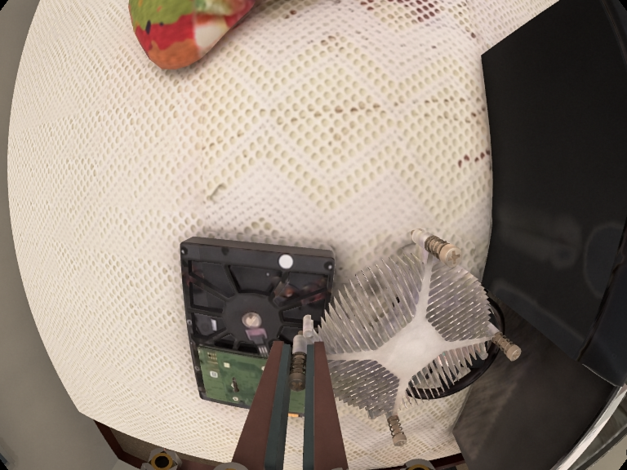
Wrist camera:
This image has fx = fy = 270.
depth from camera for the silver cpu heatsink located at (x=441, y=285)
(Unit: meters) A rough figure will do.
Maybe 0.11 m.
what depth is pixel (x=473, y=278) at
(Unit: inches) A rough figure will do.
4 in or so.
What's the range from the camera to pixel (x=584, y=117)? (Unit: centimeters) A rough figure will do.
7 cm from the camera.
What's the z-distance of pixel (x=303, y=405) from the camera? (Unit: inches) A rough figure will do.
Around 7 in.
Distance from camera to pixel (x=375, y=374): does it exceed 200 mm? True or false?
false
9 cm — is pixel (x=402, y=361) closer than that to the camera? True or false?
false
